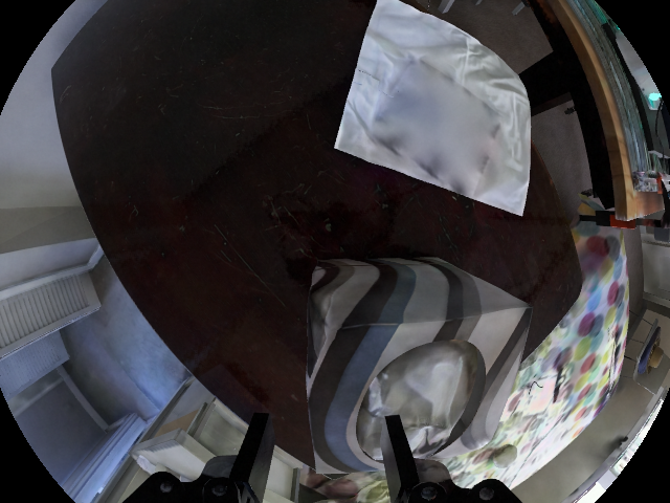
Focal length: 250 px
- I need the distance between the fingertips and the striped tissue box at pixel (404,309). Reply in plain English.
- I estimate 6.5 centimeters.
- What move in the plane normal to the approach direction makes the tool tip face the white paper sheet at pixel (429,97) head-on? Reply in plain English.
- 9.6 centimeters right and 21.0 centimeters up in the gripper's frame.
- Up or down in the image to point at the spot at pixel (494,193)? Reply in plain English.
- Looks like up.
